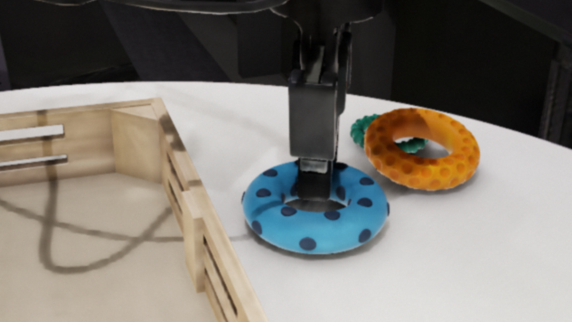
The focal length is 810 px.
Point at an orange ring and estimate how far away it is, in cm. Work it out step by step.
Location: (463, 142)
Edges: (365, 130), (476, 167)
Apparent size = sqrt((476 - 365)^2 + (167 - 130)^2) = 117 px
Real size: about 8.7 cm
Depth = focal length * real size / apparent size = 810 * 8.7 / 117 = 60.2 cm
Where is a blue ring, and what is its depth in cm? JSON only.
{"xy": [295, 229], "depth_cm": 50.3}
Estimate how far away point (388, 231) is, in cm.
54.7
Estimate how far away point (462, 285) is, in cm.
49.7
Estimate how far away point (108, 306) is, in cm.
45.9
